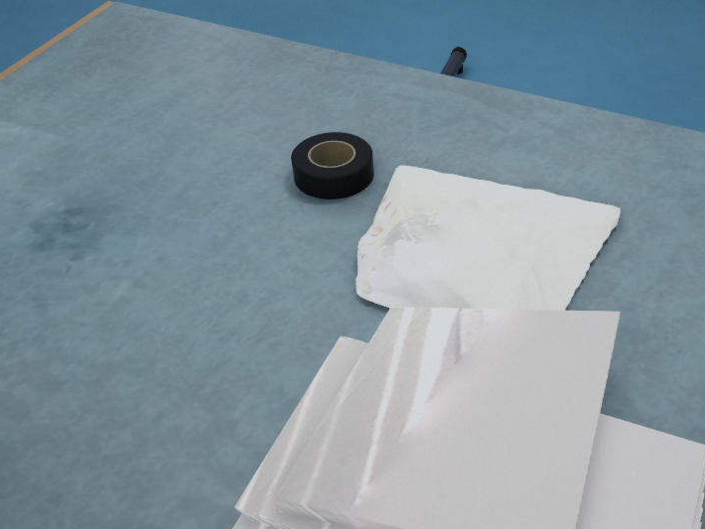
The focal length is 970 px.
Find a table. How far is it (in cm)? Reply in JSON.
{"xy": [46, 45], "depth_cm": 88.4}
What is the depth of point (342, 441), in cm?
46.3
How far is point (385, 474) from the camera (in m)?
0.448
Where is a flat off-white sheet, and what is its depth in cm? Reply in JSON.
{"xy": [423, 261], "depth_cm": 61.8}
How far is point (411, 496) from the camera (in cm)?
43.9
